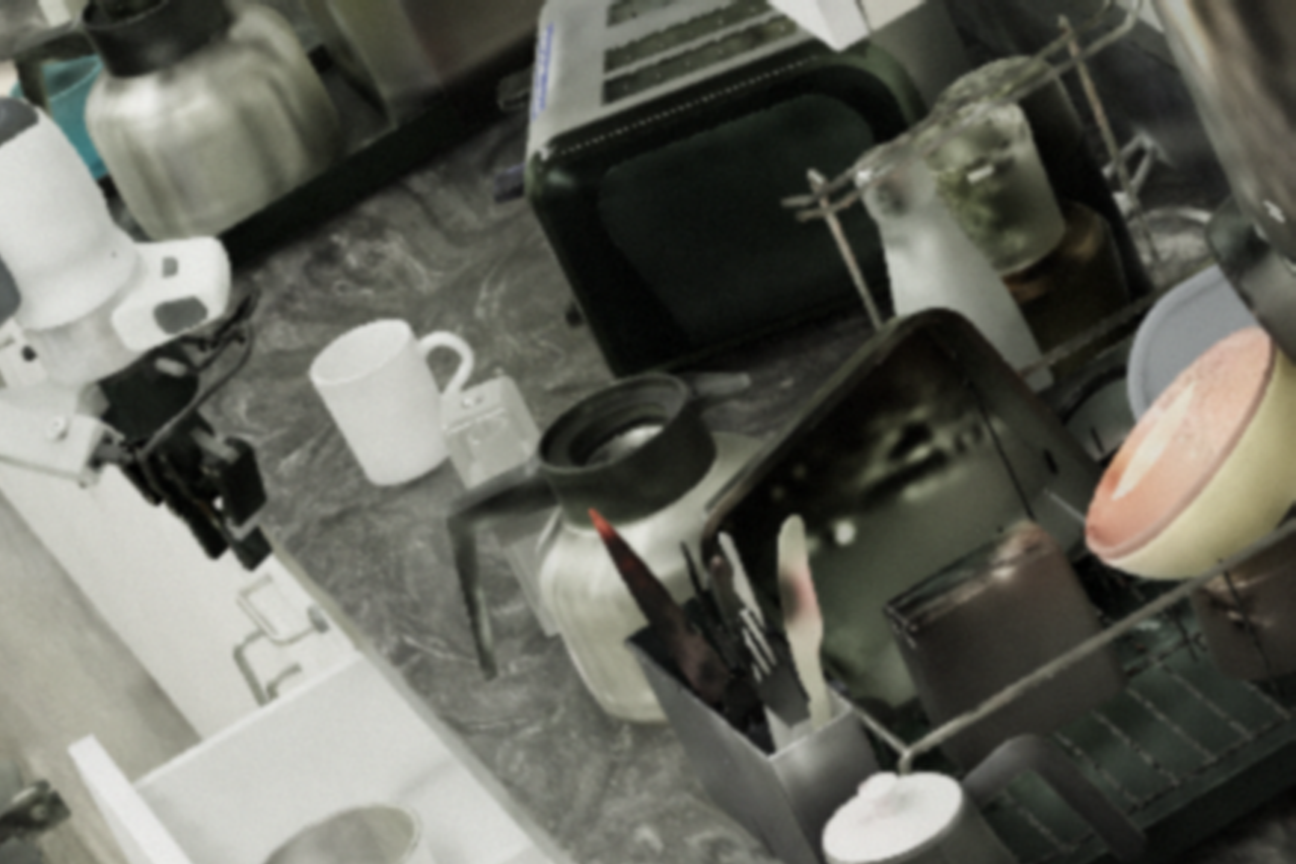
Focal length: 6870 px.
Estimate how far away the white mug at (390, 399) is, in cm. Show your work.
Physical span ≈ 9.9 cm
Edge pixels: (340, 429), (473, 352)
Apparent span = √((473 - 340)² + (429 - 352)²) = 154 px
Distance from the camera = focal length × physical span / apparent span = 6870 × 9.9 / 154 = 441.6 cm
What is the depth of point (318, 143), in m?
4.855
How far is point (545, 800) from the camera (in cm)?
399.8
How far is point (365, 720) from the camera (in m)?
4.445
